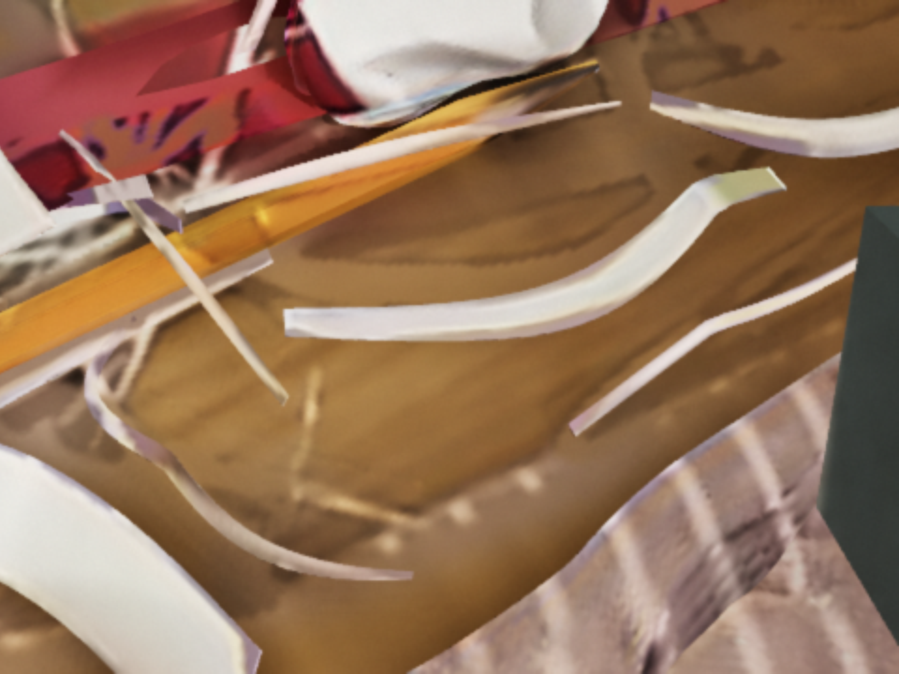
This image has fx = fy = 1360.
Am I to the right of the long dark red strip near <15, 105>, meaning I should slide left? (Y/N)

Y

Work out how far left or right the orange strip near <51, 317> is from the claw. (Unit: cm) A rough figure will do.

left: 4 cm

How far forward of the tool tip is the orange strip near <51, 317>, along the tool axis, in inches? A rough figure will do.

3 in

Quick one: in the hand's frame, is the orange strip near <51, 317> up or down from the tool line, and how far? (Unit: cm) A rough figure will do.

down: 4 cm

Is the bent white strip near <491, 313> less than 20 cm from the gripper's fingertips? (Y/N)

Y

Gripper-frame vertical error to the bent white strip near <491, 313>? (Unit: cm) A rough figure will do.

down: 4 cm

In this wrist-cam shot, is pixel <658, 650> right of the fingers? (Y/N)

Y

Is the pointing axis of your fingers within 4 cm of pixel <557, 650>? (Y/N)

N

